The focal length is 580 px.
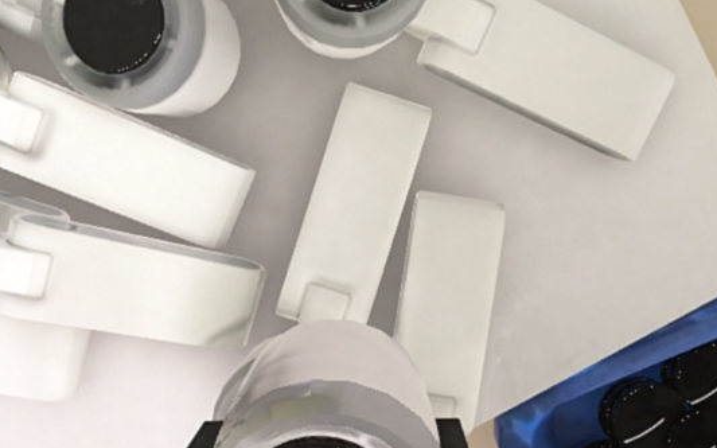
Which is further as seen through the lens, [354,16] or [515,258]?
[515,258]

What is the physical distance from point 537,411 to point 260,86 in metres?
0.197

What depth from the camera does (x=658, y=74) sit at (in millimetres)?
231

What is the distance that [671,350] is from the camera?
0.265m

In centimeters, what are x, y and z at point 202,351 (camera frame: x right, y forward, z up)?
(-7.3, 27.0, -6.0)

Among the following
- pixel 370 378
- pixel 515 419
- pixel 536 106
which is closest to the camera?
pixel 370 378

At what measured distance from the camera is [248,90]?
0.841 feet

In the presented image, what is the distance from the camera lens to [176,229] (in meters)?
0.241

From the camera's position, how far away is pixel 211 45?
21.2 cm

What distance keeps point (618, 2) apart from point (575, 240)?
0.103m

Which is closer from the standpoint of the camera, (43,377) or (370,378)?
(370,378)

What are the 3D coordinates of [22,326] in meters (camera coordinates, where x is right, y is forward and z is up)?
(-0.144, 0.247, -0.044)

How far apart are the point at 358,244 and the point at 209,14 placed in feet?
0.334

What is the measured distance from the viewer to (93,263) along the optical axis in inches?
8.84

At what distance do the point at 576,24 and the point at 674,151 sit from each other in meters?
0.078

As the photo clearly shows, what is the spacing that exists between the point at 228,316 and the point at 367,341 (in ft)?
0.346

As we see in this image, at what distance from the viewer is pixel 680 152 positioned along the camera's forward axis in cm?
25.7

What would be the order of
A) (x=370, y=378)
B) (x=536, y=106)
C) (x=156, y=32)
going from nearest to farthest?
(x=370, y=378) → (x=156, y=32) → (x=536, y=106)

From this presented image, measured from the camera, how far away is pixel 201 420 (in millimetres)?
274

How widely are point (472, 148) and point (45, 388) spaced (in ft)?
0.706

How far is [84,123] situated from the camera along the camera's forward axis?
0.751ft

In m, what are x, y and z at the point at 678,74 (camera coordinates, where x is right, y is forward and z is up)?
(0.138, 0.253, 0.064)
